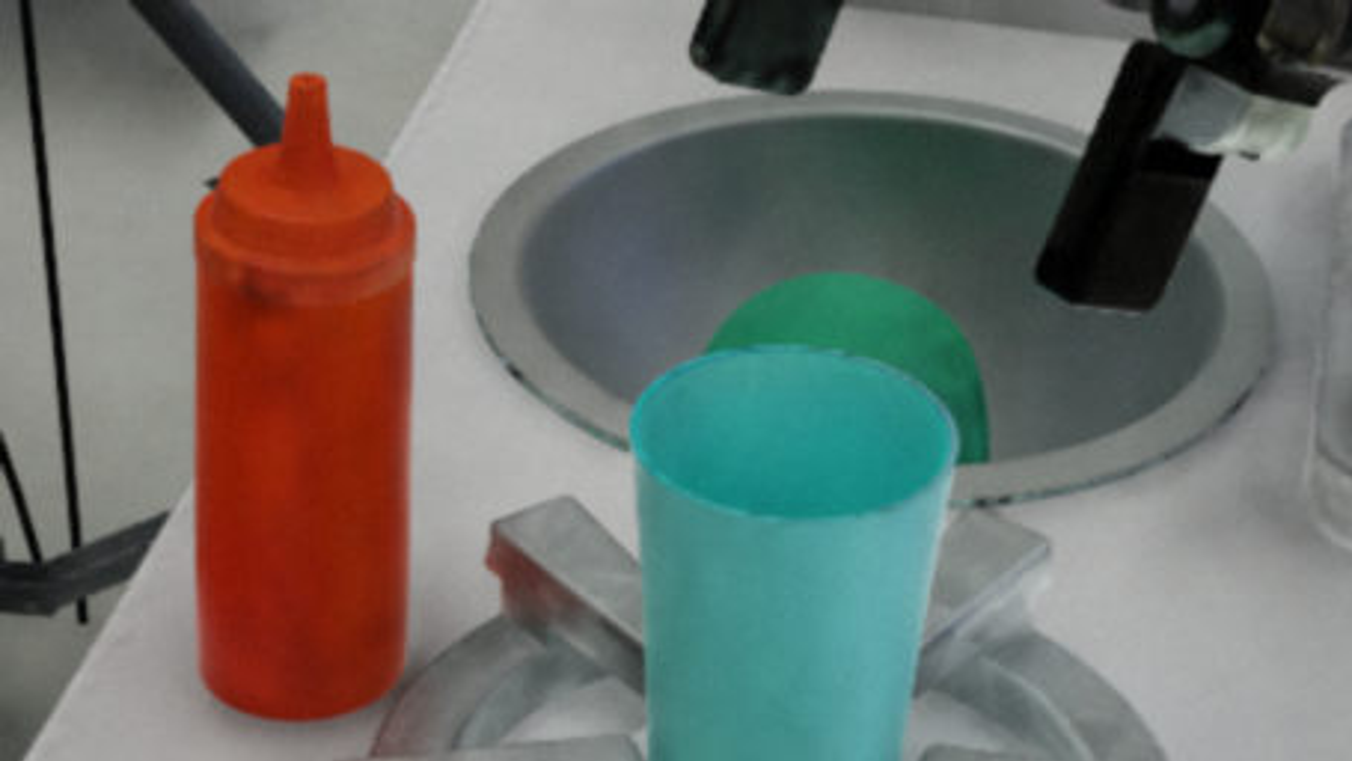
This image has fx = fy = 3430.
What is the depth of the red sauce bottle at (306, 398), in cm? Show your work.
Physical span: about 3.5 cm
Edges: (196, 398), (413, 398)
Span in the image = 413 - 196 = 217 px
Depth = focal length * physical span / span in the image = 3430 * 3.5 / 217 = 55.3 cm
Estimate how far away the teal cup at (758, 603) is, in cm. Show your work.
Physical span: about 4.3 cm
Edges: (641, 603), (926, 603)
Span in the image = 926 - 641 = 285 px
Depth = focal length * physical span / span in the image = 3430 * 4.3 / 285 = 51.8 cm
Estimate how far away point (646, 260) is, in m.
0.756
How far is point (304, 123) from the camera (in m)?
0.530
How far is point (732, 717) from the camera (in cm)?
51.5
